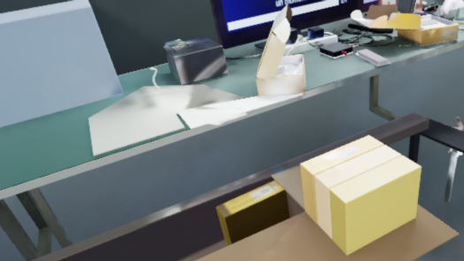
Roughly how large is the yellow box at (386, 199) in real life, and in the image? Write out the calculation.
Physical span ≈ 24.2 cm
Edges: (331, 225), (419, 184)
Span in the image = √((419 - 331)² + (225 - 184)²) = 97 px
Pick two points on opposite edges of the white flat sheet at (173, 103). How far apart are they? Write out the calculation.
Physical span ≈ 45.8 cm
Edges: (90, 130), (220, 89)
Span in the image = √((220 - 90)² + (130 - 89)²) = 136 px
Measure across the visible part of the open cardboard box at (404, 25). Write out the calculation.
Physical span ≈ 45.8 cm
Edges: (351, 13), (457, 37)
Span in the image = √((457 - 351)² + (37 - 13)²) = 109 px
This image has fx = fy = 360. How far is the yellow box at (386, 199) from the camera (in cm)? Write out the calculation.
Distance from the camera = focal length · physical span / span in the image = 360 · 24.2 / 97 = 89.8 cm
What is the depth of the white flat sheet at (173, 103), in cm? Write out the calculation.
Distance from the camera = focal length · physical span / span in the image = 360 · 45.8 / 136 = 121.2 cm
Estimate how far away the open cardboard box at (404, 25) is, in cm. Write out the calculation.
Distance from the camera = focal length · physical span / span in the image = 360 · 45.8 / 109 = 151.3 cm
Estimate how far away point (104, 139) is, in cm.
110.5
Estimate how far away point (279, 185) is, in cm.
116.9
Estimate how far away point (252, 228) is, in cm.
114.5
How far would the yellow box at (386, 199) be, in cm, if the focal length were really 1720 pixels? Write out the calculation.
Distance from the camera = focal length · physical span / span in the image = 1720 · 24.2 / 97 = 429.1 cm
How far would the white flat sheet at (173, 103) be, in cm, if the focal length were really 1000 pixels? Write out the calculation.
Distance from the camera = focal length · physical span / span in the image = 1000 · 45.8 / 136 = 336.8 cm
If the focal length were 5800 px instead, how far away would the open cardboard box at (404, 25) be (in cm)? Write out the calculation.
Distance from the camera = focal length · physical span / span in the image = 5800 · 45.8 / 109 = 2437.1 cm
